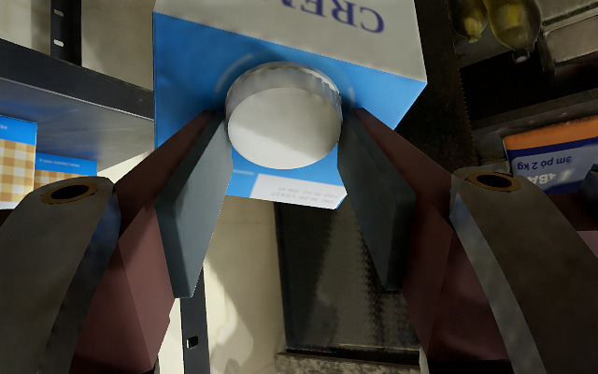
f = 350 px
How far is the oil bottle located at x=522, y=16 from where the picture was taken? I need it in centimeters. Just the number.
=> 64.8
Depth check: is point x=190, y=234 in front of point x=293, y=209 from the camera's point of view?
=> yes
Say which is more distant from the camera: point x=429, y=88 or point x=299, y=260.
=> point x=299, y=260
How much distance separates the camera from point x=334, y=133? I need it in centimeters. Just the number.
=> 10.0
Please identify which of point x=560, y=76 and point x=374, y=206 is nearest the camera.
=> point x=374, y=206
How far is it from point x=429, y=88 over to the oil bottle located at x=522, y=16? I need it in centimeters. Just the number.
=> 20.4
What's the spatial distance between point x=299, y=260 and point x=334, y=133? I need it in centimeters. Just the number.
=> 75.9
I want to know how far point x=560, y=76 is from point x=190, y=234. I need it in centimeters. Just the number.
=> 94.5
